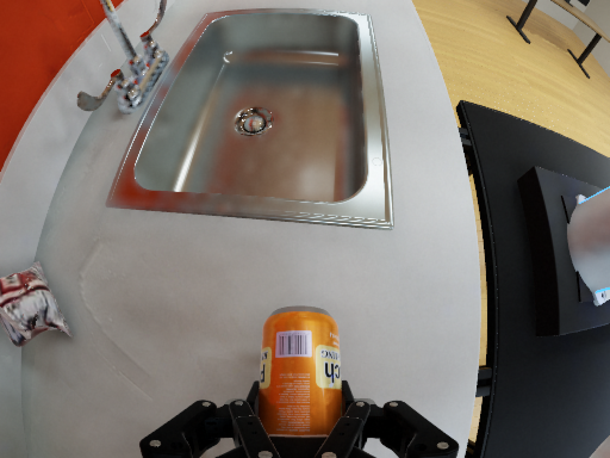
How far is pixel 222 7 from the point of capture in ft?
1.53

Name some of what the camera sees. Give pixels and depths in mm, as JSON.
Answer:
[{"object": "sink strainer", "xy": [254, 121], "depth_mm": 483}]

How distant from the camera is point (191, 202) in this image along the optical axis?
11.77 inches

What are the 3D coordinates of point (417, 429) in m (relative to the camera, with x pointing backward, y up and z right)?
(-0.099, -0.094, 0.053)

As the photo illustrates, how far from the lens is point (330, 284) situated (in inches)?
10.68

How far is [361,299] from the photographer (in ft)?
0.87

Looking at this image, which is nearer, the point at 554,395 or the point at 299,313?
the point at 299,313

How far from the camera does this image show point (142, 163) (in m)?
0.33

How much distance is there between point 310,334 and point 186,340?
0.513 feet

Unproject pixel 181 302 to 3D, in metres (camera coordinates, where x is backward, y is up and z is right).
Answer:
(-0.263, -0.076, -0.128)

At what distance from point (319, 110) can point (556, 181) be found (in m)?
0.45

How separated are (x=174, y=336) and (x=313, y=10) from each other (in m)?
0.62

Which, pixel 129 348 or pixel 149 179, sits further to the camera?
pixel 149 179

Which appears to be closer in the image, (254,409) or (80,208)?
(254,409)

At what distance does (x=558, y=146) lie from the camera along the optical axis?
412mm

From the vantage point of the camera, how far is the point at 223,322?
257mm

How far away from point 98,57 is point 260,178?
390 millimetres

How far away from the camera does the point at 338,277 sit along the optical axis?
10.78 inches
